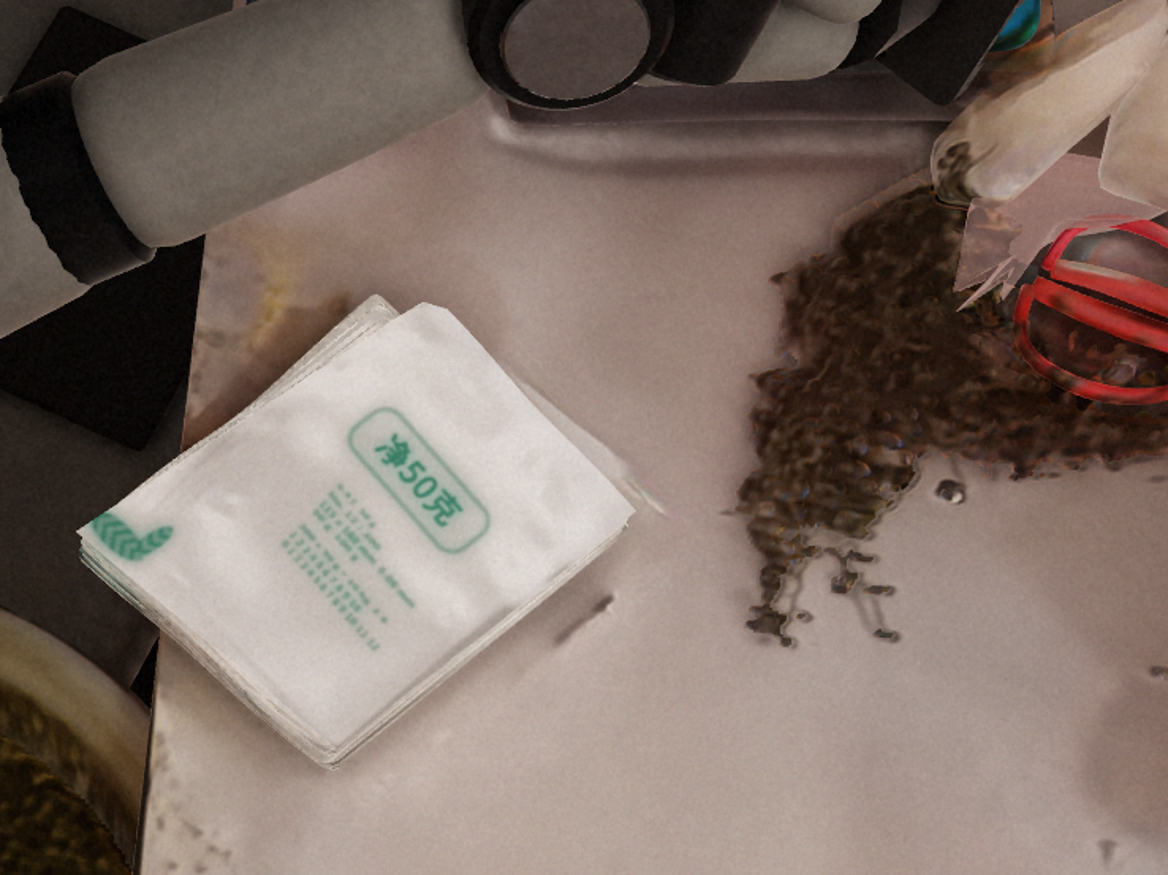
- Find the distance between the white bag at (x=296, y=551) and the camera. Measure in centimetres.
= 107.8
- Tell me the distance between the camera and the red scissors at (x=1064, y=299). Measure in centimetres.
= 117.9
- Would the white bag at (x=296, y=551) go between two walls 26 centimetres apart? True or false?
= true
